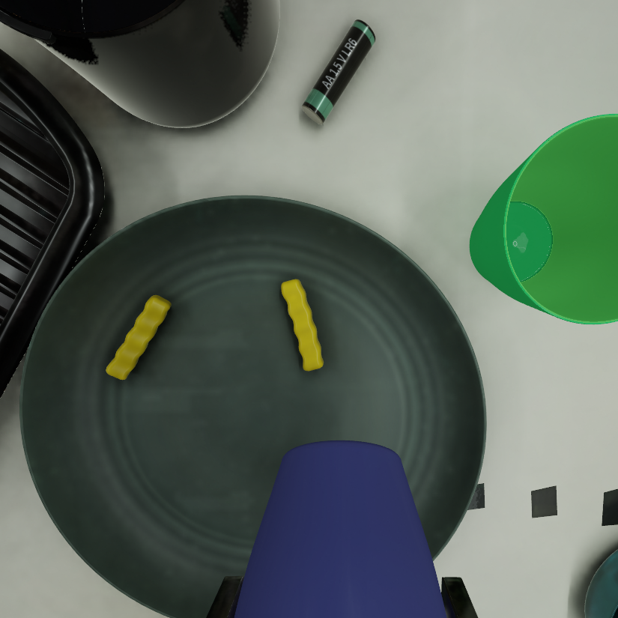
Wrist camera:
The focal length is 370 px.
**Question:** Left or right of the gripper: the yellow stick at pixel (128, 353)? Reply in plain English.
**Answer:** It's left for the yellow stick at pixel (128, 353).

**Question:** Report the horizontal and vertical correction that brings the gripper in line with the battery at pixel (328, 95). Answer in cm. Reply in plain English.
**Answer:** Adjust 0.8cm left and 21.7cm up.

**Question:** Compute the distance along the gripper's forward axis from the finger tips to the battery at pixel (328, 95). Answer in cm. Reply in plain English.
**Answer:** Close to 7.2cm.

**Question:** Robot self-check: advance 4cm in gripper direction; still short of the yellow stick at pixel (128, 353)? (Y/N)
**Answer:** Y

